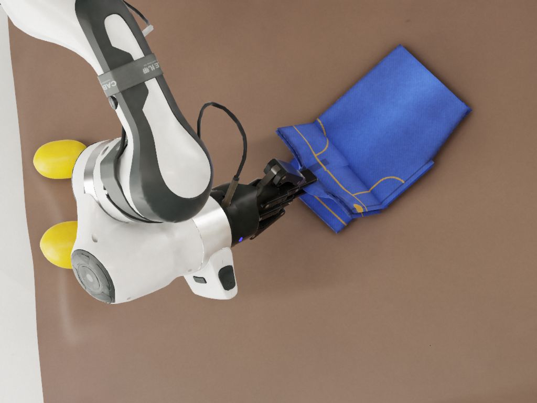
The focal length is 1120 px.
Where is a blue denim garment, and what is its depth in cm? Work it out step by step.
Pixel: (411, 127)
Opposite edges: (344, 93), (408, 187)
Apparent size = √((408 - 344)² + (187 - 93)²) = 114 px
Actual size ≈ 16.2 cm
Distance from the camera = focal length × actual size / apparent size = 1120 × 16.2 / 114 = 159.2 cm
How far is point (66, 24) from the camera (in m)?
1.158
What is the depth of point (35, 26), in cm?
118.1
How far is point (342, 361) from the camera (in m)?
1.462
